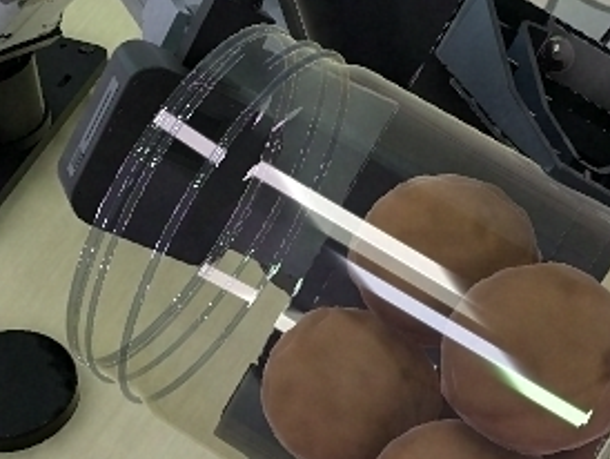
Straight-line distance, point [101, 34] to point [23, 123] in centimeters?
Looks like 14.6 cm.
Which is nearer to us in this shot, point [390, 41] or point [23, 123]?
Looks like point [390, 41].
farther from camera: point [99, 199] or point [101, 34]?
Farther: point [101, 34]
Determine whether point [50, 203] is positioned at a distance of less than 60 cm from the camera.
Nope.
